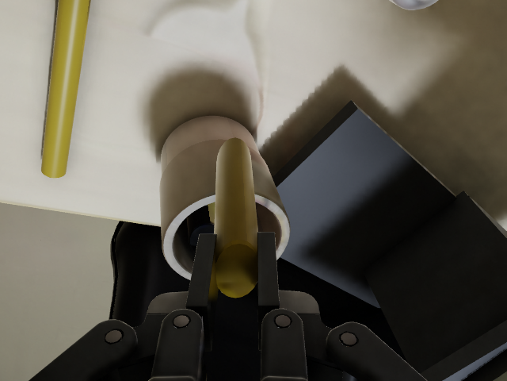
[request] How far ahead, along the approach direction, is the yellow rod at pixel 56,122 from the gripper fingers?
[reply] 6.6 in
[request] how much left or right till im lined up with the yellow rod at pixel 56,122
[reply] left: 5.5 in
